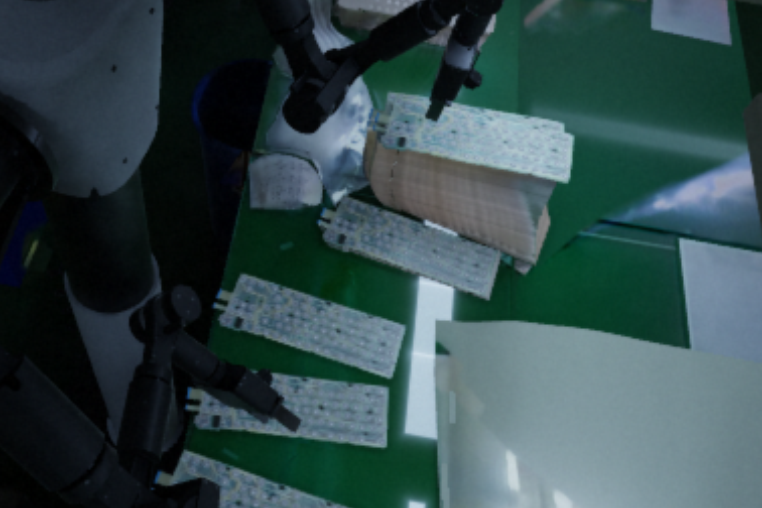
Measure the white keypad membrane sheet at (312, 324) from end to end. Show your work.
Actual size ≈ 37.4 cm
Endpoints: (217, 294), (399, 352)
Size in the image = √((399 - 217)² + (352 - 294)²) = 191 px
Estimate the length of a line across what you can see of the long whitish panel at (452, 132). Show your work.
Actual size ≈ 37.6 cm
Endpoints: (374, 117), (572, 156)
Size in the image = √((572 - 374)² + (156 - 117)²) = 202 px
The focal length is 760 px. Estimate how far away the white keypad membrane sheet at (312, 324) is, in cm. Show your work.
Depth = focal length × actual size / size in the image = 760 × 37.4 / 191 = 148.8 cm
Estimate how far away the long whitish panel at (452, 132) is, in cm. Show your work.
Depth = focal length × actual size / size in the image = 760 × 37.6 / 202 = 141.5 cm
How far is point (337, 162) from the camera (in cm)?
164.7
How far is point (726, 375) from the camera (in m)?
1.440
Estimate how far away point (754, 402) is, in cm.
141.9
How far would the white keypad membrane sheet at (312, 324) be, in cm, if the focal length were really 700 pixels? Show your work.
Depth = focal length × actual size / size in the image = 700 × 37.4 / 191 = 137.1 cm
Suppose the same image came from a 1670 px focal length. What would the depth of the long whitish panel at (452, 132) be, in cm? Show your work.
Depth = focal length × actual size / size in the image = 1670 × 37.6 / 202 = 310.9 cm
